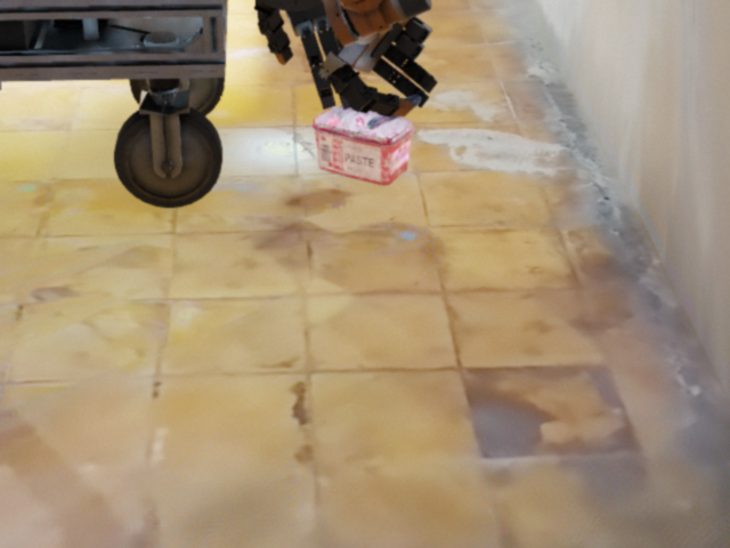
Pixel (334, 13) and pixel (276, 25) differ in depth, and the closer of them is pixel (334, 13).
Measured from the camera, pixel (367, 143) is 237 cm away.
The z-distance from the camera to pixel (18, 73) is 211 cm.
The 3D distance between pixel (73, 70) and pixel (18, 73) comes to 8 cm.
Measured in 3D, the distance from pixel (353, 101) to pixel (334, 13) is 26 cm.
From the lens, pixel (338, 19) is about 204 cm away.
